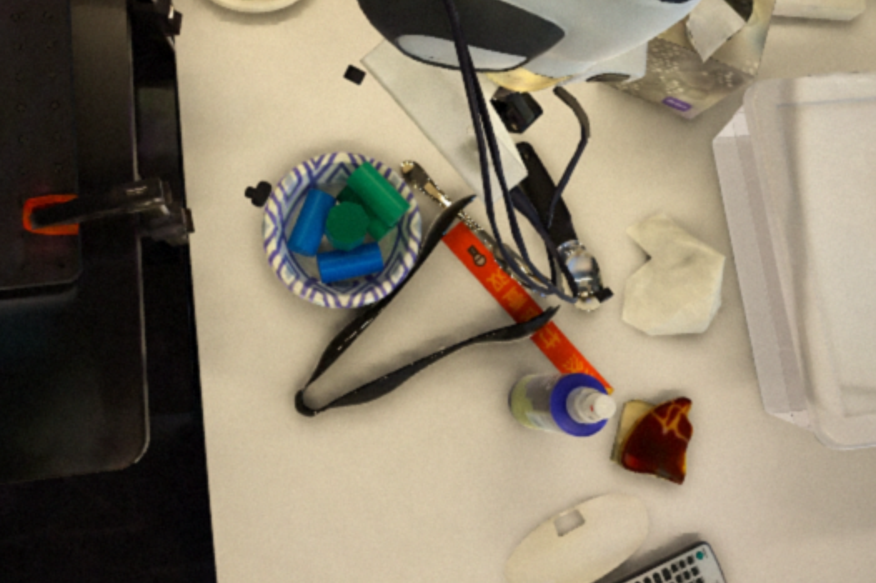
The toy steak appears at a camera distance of 30 inches.
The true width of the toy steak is 2 inches.
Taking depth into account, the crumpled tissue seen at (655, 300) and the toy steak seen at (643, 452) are 6 inches apart.
